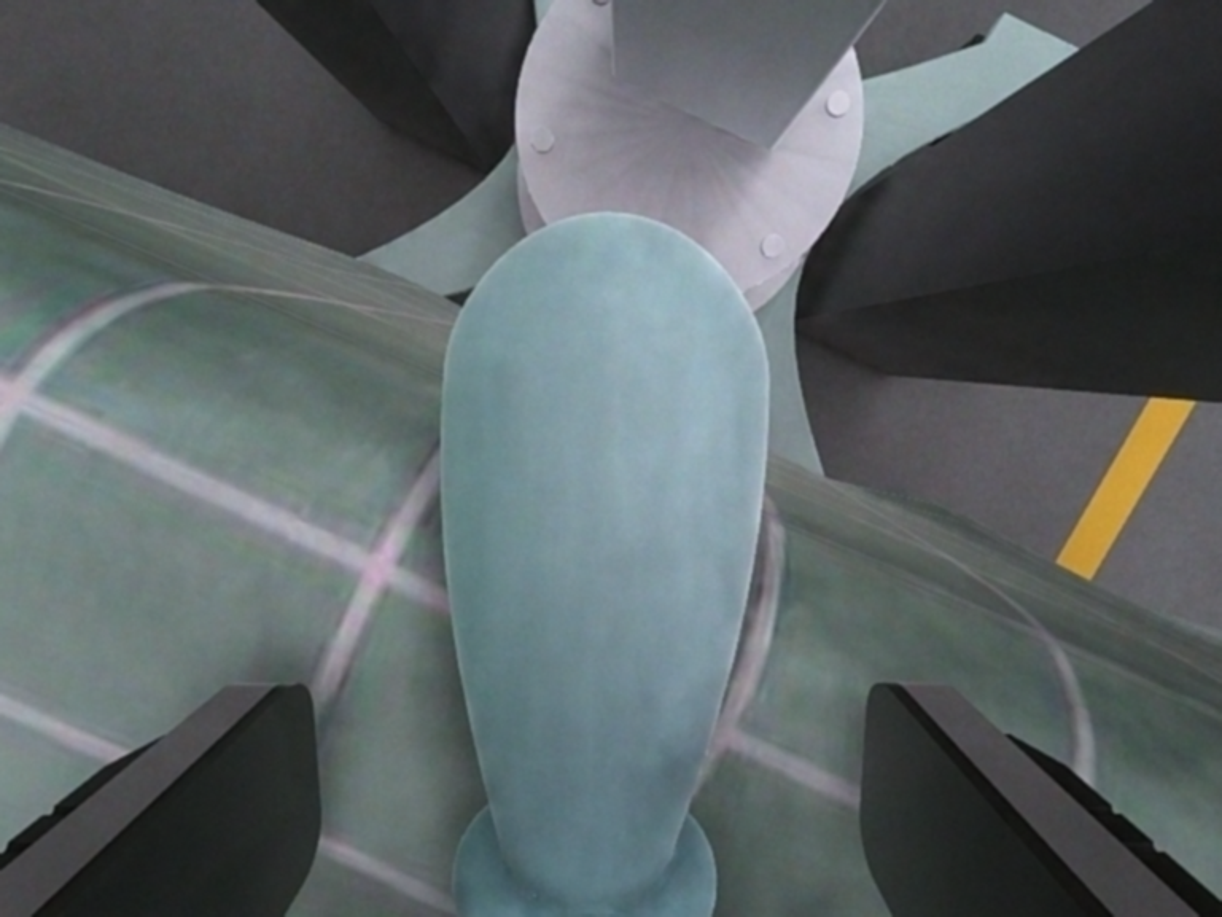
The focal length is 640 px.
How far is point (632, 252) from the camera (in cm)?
4.9
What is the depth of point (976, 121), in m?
0.440
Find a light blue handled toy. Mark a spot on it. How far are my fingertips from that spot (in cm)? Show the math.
Where the fingertips would meet: pixel (589, 772), depth ≈ 6.8 cm
Light blue handled toy: pixel (602, 378), depth ≈ 4.6 cm
Forward = object depth - fingertip depth = 4.6 - 6.8 = -2.2 cm
Right of the fingertips ≈ 0.2 cm
Down from the fingertips ≈ -3.9 cm
Total distance = √(forward² + right² + down²) = √((-2.2)² + 0.2² + (-3.9)²) = 4.5 cm
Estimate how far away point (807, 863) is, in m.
0.084
